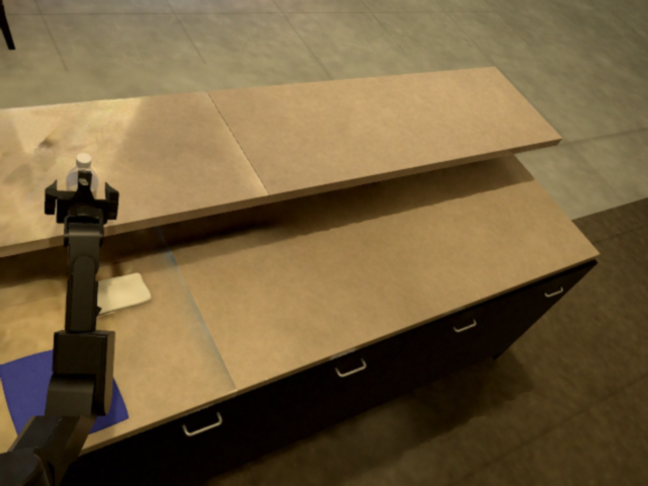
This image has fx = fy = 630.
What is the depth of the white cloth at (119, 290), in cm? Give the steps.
Actual size ≈ 8.9 cm
Edge pixels: (116, 277), (125, 308)
Size in the image = √((125 − 116)² + (308 − 277)²) = 32 px
Distance = focal length × actual size / size in the image = 630 × 8.9 / 32 = 175.2 cm
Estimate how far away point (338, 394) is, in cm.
215.0
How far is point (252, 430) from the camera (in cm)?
198.7
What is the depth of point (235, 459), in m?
2.155
